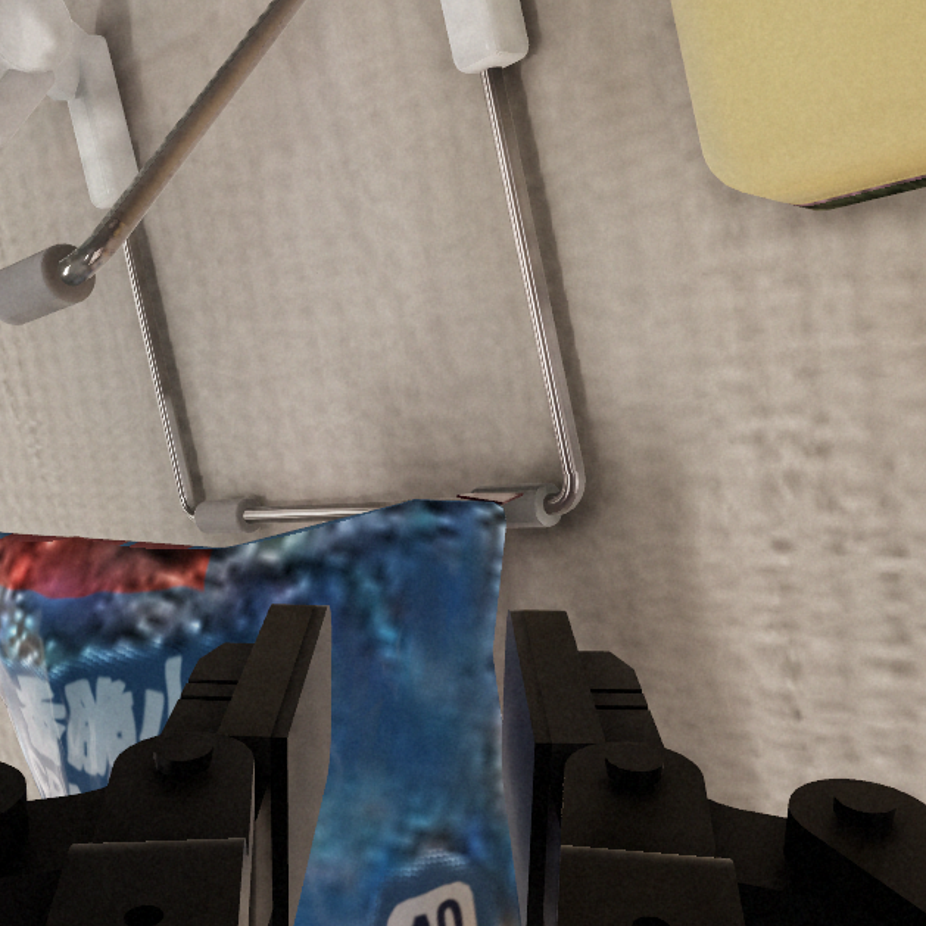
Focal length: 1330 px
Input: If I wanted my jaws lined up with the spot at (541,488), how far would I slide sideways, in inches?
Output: 1 in to the right
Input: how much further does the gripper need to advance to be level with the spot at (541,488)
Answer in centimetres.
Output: Approx. 11 cm
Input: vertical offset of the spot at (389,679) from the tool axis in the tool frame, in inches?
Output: 1 in down
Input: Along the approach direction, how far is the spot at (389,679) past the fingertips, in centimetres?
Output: Approx. 7 cm
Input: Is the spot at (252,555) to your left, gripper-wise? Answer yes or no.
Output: Yes
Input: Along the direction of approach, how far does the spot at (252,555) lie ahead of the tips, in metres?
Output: Approx. 0.08 m
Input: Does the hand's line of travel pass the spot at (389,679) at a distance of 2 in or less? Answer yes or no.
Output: Yes
